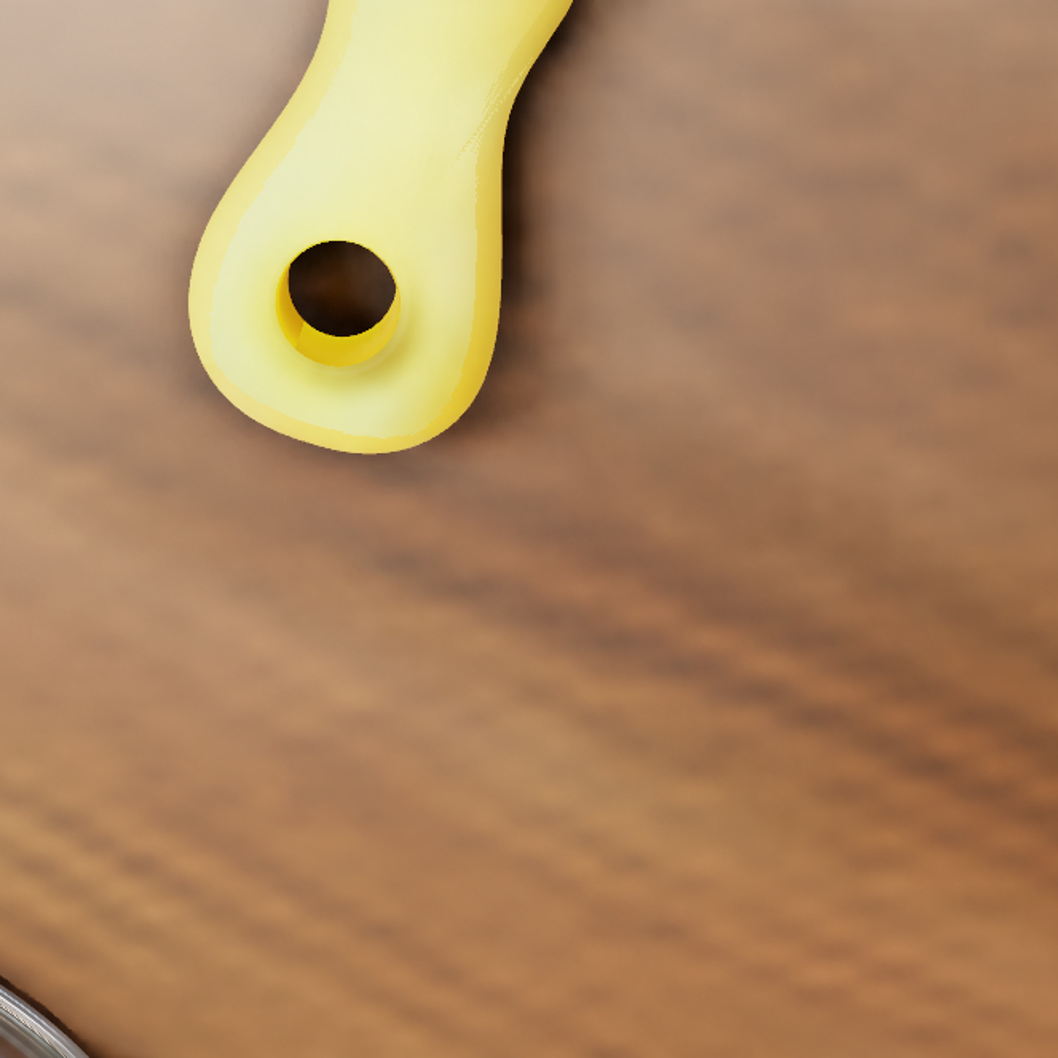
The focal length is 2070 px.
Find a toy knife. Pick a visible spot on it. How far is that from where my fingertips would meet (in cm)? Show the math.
Where the fingertips would meet: pixel (477, 863), depth ~ 7.1 cm
Toy knife: pixel (439, 101), depth ~ 14.0 cm
Forward = object depth - fingertip depth = 14.0 - 7.1 = 6.9 cm
Right of the fingertips ~ 0.1 cm
Down from the fingertips ~ -4.8 cm
Distance = sqrt(forward**2 + right**2 + down**2) = sqrt(6.9**2 + 0.1**2 + (-4.8)**2) = 8.4 cm
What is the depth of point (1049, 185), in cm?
15.8
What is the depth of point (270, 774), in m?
0.180
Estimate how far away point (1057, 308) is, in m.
0.161
